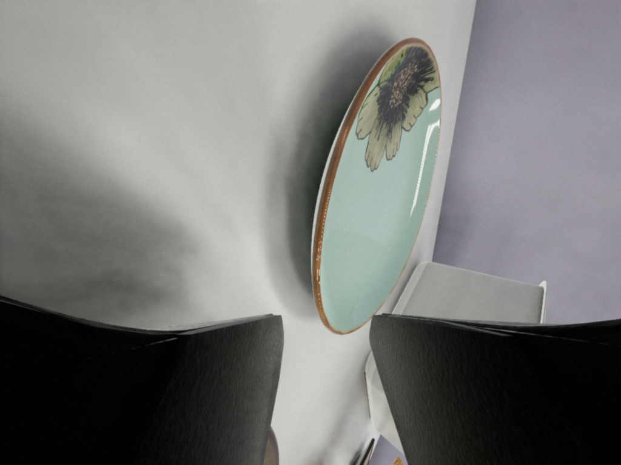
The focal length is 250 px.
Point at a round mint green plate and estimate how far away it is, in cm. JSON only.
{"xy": [404, 118], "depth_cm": 19.1}
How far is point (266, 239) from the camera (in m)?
0.120
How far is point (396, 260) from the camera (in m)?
0.256
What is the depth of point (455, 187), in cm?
44.5
